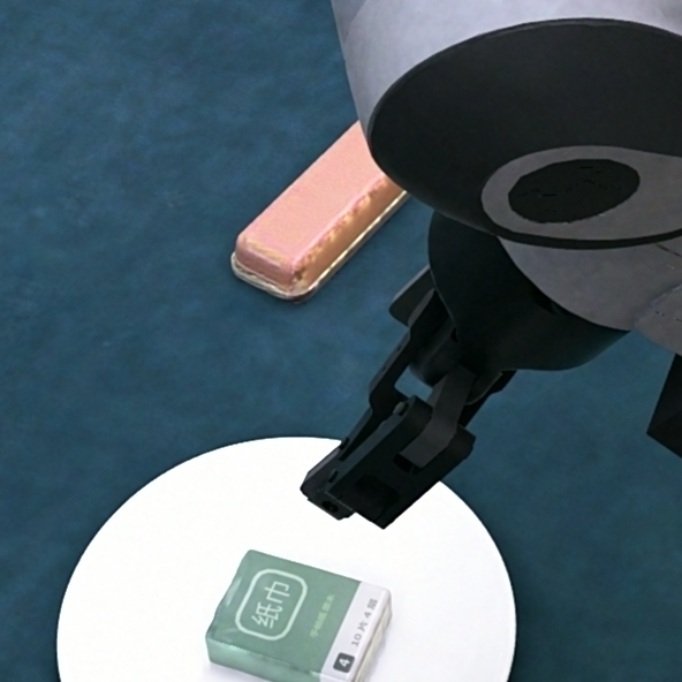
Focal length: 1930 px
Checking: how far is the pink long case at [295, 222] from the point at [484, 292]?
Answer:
About 433 mm, straight-line.
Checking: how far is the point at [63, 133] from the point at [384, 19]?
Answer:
About 691 mm, straight-line.
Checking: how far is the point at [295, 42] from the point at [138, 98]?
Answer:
About 103 mm, straight-line.
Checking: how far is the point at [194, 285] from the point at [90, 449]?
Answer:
About 120 mm, straight-line.
